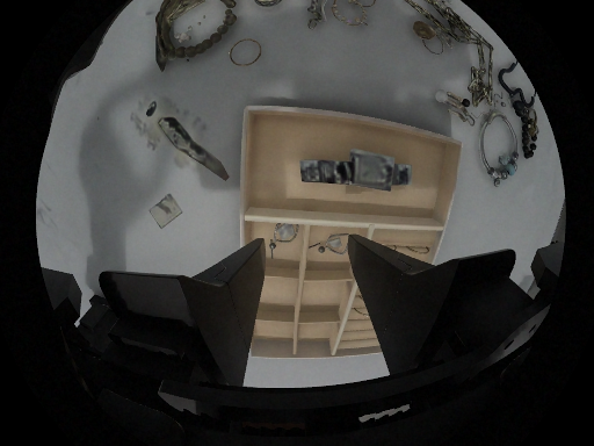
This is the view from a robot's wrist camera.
What's the forward offset of the beaded hoop at pixel 343,19 from the fingertips along the tool axis?
(A) 3.0 in
(B) 1.9 in
Answer: (B)
Does the silver charm bangle at pixel 509,167 appear on the left or right relative to the tool tip?
(A) left
(B) right
Answer: (B)
What's the remaining forward stroke to the brown beaded bracelet at pixel 165,19?
(A) 1.7 in
(B) 0.9 in
Answer: (A)
Is the separation between the silver wristwatch at pixel 374,164 and the tool tip below 4 in?
(A) Yes
(B) No
Answer: (A)
Which way is the bronze chain necklace at pixel 485,92 from the gripper, left or right?
(A) right
(B) left
Answer: (A)
What horizontal-and-vertical displacement aligns the gripper with the beaded hoop at pixel 343,19?
(A) left by 1.2 in; up by 5.9 in
(B) left by 1.2 in; down by 5.9 in
(C) right by 1.2 in; down by 5.9 in
(D) right by 1.2 in; up by 5.9 in
Answer: (D)
How far do the arm's fingertips sit from the surface at 446,217?
(A) 1.1 in
(B) 2.2 in
(C) 9.4 in
(D) 4.5 in
Answer: (D)
Shift needed to aim at the brown beaded bracelet at pixel 165,19, excluding any forward motion?
(A) right by 4.1 in; up by 6.4 in
(B) left by 4.1 in; up by 6.4 in
(C) right by 4.1 in; down by 6.4 in
(D) left by 4.1 in; down by 6.4 in
Answer: (B)
